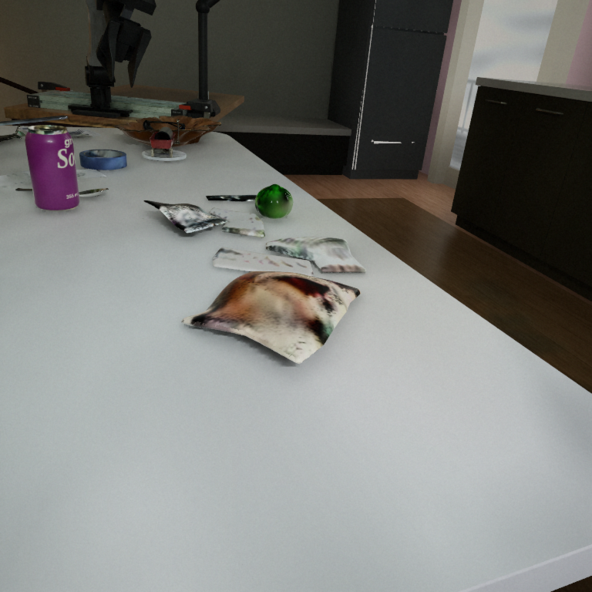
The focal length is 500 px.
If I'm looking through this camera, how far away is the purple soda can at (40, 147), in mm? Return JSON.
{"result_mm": 737}
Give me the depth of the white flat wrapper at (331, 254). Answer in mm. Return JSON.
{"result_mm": 685}
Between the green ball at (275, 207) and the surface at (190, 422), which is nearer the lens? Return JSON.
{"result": "surface at (190, 422)"}
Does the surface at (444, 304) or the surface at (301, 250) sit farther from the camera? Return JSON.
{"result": "surface at (301, 250)"}
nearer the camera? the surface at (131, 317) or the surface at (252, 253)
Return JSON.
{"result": "surface at (131, 317)"}
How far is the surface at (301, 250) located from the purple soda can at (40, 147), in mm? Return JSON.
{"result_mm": 413}
